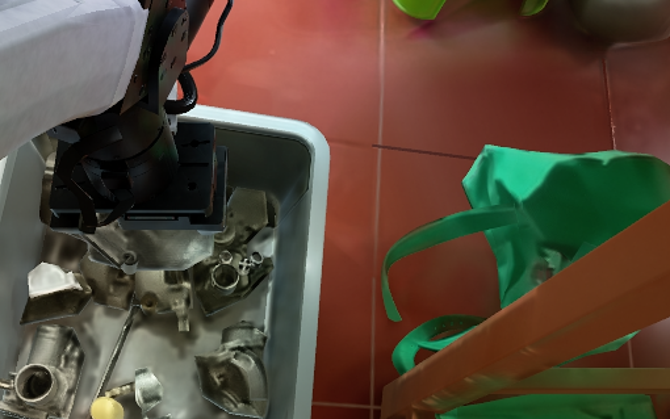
Would point (201, 380) be farther from the viewpoint than point (490, 380)? Format: JSON
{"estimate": true}
the depth at the small metal fitting seen at (146, 392)? Report lengths in centimetres. No need to be exact. Format: JSON
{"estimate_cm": 77}
Estimate the distance that separates point (15, 180) and the small metal fitting seen at (146, 392). Report lengths in centimetres. No need to be exact. Format: JSON
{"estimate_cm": 23}
Of the two, point (15, 180) and point (218, 220), which is closest to the camera? Format: JSON
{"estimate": "point (218, 220)"}
